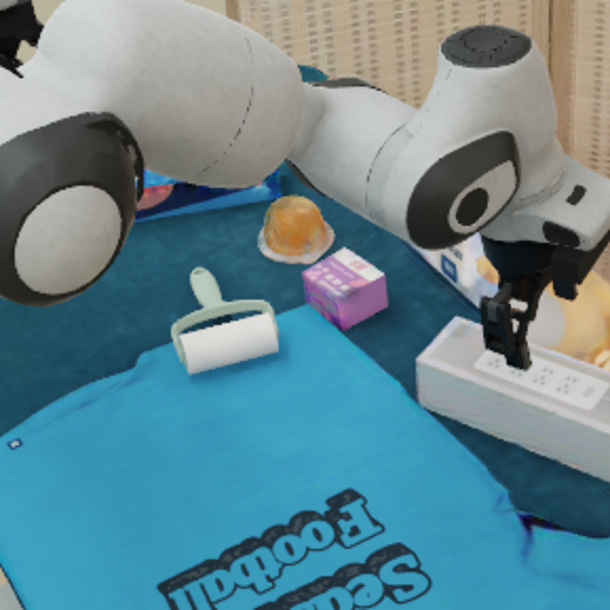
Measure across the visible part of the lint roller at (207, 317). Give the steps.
True size ≈ 10.6 cm
Edges: (173, 326), (268, 302)
Apparent size = √((268 − 173)² + (326 − 302)²) = 98 px
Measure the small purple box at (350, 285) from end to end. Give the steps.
True size ≈ 8.6 cm
Edges: (312, 306), (379, 270)
Apparent size = √((379 − 312)² + (306 − 270)²) = 76 px
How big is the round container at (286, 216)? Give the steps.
True size ≈ 8.5 cm
Edges: (261, 230), (331, 230)
Apparent size = 331 − 261 = 70 px
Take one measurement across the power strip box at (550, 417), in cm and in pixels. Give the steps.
True size ≈ 9.9 cm
Edges: (536, 453), (574, 359)
Apparent size = √((574 − 536)² + (453 − 359)²) = 101 px
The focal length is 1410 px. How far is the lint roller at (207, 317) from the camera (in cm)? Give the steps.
Distance from the camera = focal length × true size ÷ apparent size = 1410 × 10.6 ÷ 98 = 152.5 cm
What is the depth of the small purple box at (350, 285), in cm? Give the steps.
Distance from the camera = focal length × true size ÷ apparent size = 1410 × 8.6 ÷ 76 = 159.6 cm
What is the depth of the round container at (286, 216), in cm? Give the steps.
Distance from the camera = focal length × true size ÷ apparent size = 1410 × 8.5 ÷ 70 = 171.2 cm
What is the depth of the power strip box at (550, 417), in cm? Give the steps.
Distance from the camera = focal length × true size ÷ apparent size = 1410 × 9.9 ÷ 101 = 138.2 cm
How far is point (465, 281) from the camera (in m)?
1.542
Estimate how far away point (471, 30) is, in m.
1.092
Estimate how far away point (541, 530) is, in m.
1.279
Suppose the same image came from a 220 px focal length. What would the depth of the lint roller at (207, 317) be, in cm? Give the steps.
Distance from the camera = focal length × true size ÷ apparent size = 220 × 10.6 ÷ 98 = 23.8 cm
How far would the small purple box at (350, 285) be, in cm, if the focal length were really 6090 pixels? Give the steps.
Distance from the camera = focal length × true size ÷ apparent size = 6090 × 8.6 ÷ 76 = 689.1 cm
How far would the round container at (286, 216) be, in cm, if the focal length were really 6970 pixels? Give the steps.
Distance from the camera = focal length × true size ÷ apparent size = 6970 × 8.5 ÷ 70 = 846.4 cm
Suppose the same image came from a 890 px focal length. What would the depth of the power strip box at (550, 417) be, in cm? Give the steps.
Distance from the camera = focal length × true size ÷ apparent size = 890 × 9.9 ÷ 101 = 87.2 cm
